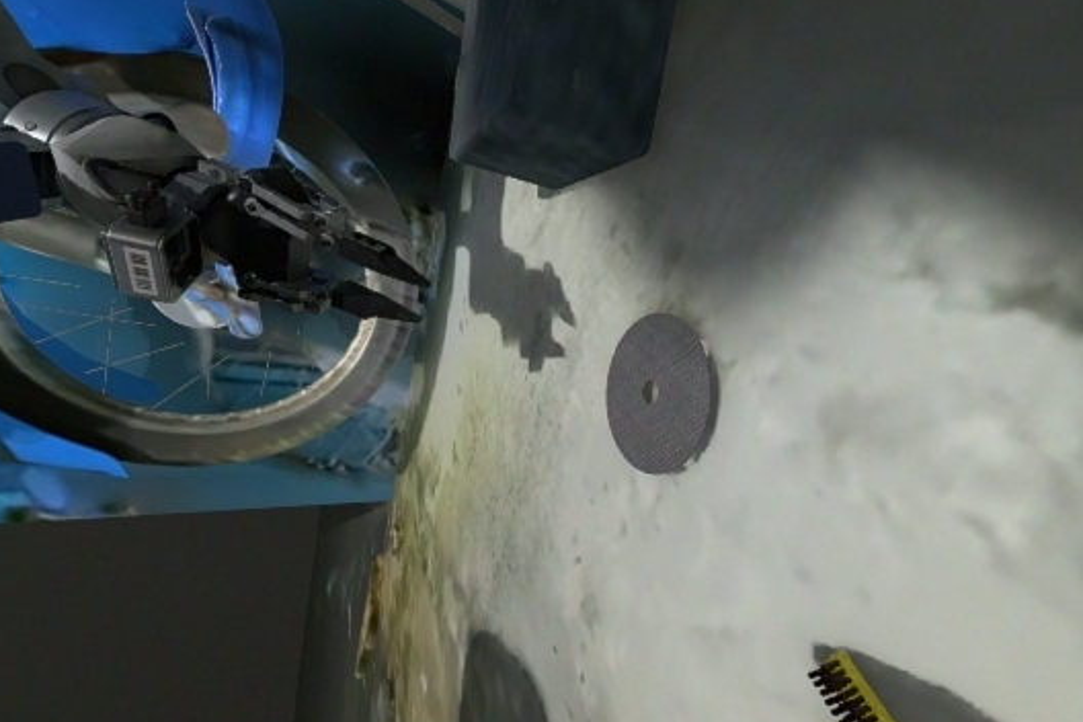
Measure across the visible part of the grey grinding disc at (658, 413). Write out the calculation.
True size: about 10.5 cm
Endpoints: (658, 312), (658, 475)
Size in the image = 475 - 312 = 163 px
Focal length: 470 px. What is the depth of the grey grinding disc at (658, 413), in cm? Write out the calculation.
Depth = focal length * true size / size in the image = 470 * 10.5 / 163 = 30.3 cm
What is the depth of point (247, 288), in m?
0.317
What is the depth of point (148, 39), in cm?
53.9
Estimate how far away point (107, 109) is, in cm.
29.9
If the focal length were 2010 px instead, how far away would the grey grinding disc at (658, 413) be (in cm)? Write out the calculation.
Depth = focal length * true size / size in the image = 2010 * 10.5 / 163 = 129.5 cm
